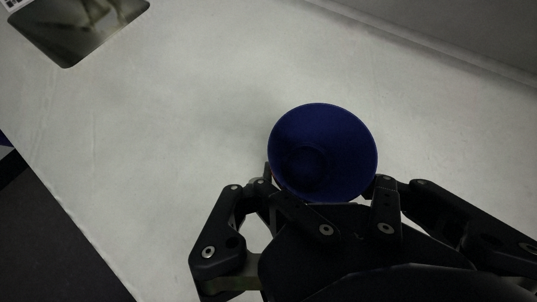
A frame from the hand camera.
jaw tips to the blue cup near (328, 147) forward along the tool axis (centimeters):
0.7
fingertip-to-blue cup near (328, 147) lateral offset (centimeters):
right: 2.2
